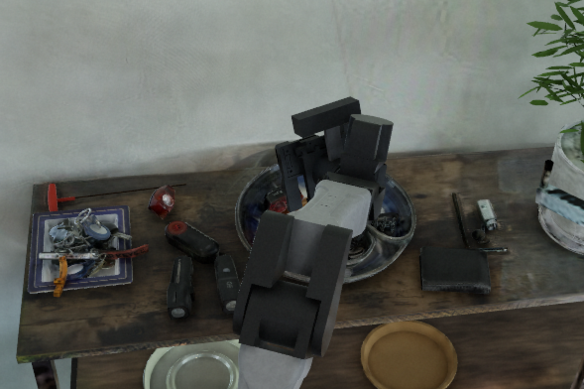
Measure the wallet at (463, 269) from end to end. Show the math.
Actual span ≈ 10.7 cm
Endpoints: (419, 268), (489, 271)
Span in pixels = sqrt((489 - 419)^2 + (271 - 268)^2) = 70 px
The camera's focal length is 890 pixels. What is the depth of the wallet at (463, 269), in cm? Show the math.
Distance from the camera = focal length * actual span / span in pixels = 890 * 10.7 / 70 = 136.0 cm
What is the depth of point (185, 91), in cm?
141.9
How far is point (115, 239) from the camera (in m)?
1.355
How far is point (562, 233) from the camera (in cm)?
146.1
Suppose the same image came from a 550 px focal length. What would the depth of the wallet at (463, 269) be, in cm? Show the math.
Distance from the camera = focal length * actual span / span in pixels = 550 * 10.7 / 70 = 84.1 cm
